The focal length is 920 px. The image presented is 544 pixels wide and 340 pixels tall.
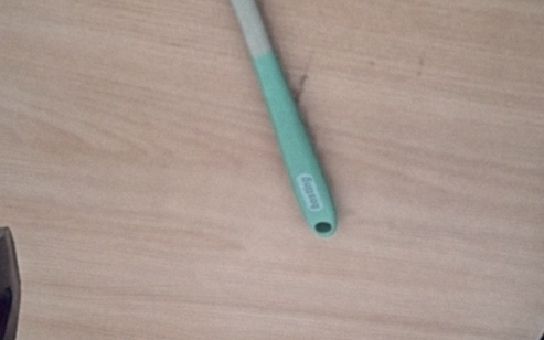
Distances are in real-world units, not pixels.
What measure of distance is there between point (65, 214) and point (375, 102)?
153mm

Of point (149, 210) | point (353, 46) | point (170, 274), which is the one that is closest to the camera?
point (353, 46)

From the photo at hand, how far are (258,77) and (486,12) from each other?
0.087 meters

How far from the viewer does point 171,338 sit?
48.6 cm

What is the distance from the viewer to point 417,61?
1.144 feet

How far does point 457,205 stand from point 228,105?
113mm

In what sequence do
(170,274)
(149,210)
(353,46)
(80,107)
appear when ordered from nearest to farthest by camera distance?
(353,46) < (80,107) < (149,210) < (170,274)

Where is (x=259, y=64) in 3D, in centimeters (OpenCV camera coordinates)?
(-0.5, -3.9, 34.3)

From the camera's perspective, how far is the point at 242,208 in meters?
0.412

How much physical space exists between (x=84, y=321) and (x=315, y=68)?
0.205 m

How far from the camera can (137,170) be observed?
1.305 ft

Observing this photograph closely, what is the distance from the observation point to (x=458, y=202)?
40.3cm

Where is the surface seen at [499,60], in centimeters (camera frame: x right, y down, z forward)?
(8.6, -4.2, 34.7)

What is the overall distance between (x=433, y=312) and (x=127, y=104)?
0.192 m

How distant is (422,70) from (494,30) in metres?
0.031

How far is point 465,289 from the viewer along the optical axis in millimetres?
447

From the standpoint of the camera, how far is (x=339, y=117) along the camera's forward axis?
0.371 m

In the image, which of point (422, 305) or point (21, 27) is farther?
point (422, 305)

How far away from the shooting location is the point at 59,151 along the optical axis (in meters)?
0.392

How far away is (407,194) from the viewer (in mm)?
401

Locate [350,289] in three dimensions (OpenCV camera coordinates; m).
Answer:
(0.038, 0.059, 0.451)

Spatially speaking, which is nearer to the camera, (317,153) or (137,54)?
(137,54)
